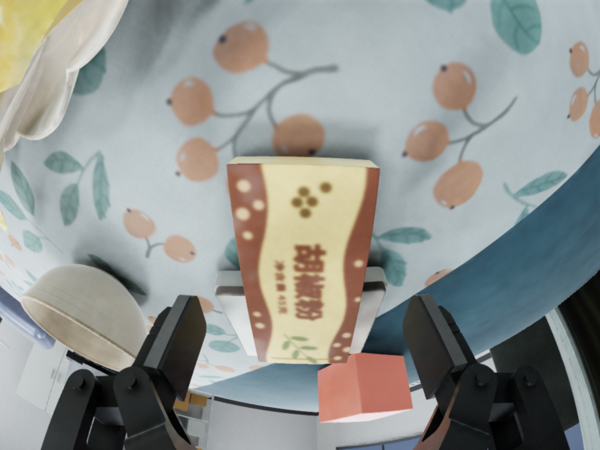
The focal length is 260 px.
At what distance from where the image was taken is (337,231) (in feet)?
0.339

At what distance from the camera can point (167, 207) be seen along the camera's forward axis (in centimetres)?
12.3

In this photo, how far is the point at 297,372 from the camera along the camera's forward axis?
11.50 inches

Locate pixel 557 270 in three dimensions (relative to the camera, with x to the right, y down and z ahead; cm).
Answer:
(27.0, 4.8, 17.2)

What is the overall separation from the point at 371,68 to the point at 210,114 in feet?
0.213

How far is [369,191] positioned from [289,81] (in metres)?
0.051

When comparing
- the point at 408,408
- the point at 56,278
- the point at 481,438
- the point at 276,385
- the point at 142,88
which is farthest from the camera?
the point at 276,385

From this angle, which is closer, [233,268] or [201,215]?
[201,215]

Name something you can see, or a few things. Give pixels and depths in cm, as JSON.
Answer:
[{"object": "salmon-pink cube", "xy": [380, 379], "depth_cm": 22.5}, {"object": "beige bowl", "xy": [80, 298], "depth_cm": 11.5}]

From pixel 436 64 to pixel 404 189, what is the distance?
60mm

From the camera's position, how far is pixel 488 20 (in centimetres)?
6.0

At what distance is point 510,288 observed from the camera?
0.598 ft

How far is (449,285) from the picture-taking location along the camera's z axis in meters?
0.170

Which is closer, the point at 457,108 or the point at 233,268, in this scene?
the point at 457,108

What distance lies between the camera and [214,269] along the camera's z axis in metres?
0.155

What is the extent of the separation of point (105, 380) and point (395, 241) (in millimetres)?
147

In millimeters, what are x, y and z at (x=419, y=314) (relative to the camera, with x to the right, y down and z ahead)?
(45, 34, 86)

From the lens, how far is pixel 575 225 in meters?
0.131
